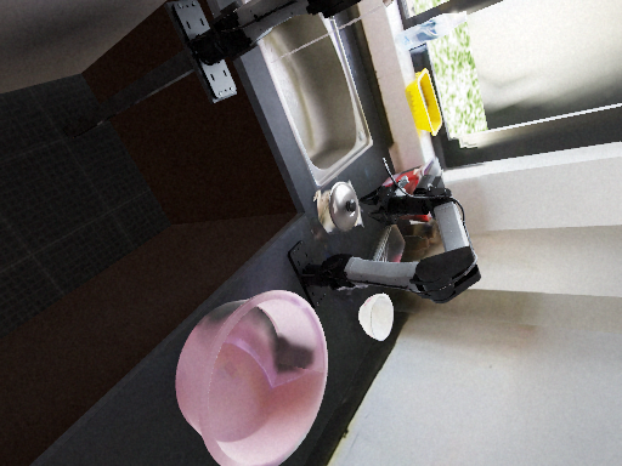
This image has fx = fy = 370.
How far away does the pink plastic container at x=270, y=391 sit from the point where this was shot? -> The depth of the pink plastic container at x=270, y=391 is 936 mm.
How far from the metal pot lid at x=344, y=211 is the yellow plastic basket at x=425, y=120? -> Going straight from the yellow plastic basket at x=425, y=120 to the metal pot lid at x=344, y=211 covers 485 mm.
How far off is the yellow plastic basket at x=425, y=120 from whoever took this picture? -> The camera sees the yellow plastic basket at x=425, y=120 at a depth of 1334 mm.
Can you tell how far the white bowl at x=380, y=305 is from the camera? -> From where the picture was taken, the white bowl at x=380, y=305 is about 1329 mm away.
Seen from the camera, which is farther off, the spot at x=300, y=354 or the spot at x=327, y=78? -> In this photo, of the spot at x=300, y=354 and the spot at x=327, y=78, the more distant one is the spot at x=327, y=78.
